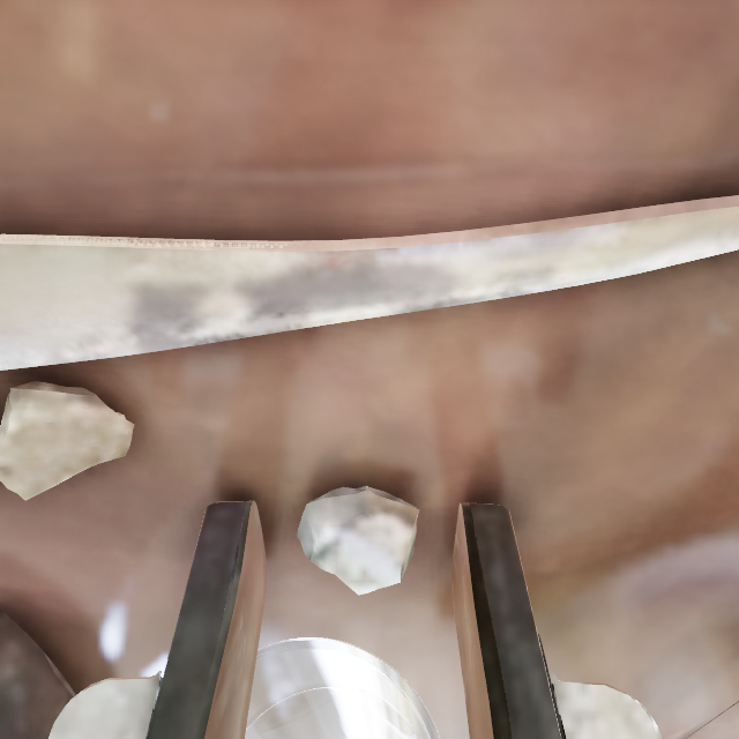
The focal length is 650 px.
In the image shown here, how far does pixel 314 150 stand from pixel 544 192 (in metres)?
0.03

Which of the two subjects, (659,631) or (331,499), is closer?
(331,499)

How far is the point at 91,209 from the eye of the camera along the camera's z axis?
0.07 metres

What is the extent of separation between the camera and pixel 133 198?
0.07 metres

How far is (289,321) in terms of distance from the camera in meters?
0.07

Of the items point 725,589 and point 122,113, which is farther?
point 725,589

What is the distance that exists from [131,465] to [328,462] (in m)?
0.03

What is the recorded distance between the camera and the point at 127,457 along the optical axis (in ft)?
0.32

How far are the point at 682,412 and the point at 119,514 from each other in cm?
8.6

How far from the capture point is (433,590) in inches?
4.64

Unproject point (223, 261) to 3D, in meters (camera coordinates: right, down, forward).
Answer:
(-0.014, -0.011, 0.064)

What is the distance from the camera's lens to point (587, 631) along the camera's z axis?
0.415ft

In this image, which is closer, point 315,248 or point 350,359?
point 315,248

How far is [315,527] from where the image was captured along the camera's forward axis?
9.7 centimetres

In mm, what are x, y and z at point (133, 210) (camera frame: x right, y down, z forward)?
(-26, -17, 72)

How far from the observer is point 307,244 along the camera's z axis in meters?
0.06

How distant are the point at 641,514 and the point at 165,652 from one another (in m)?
0.10
